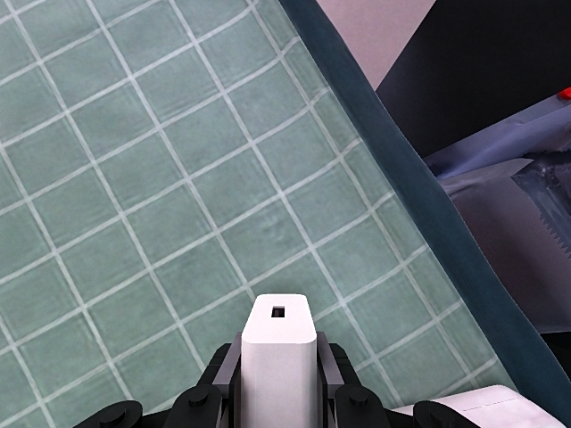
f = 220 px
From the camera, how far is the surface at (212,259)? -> 5.5 inches
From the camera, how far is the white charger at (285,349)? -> 2.7 inches
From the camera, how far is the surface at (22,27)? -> 5.8 inches
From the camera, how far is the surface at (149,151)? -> 5.6 inches
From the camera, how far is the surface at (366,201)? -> 5.5 inches
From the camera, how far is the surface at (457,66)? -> 9.5 inches
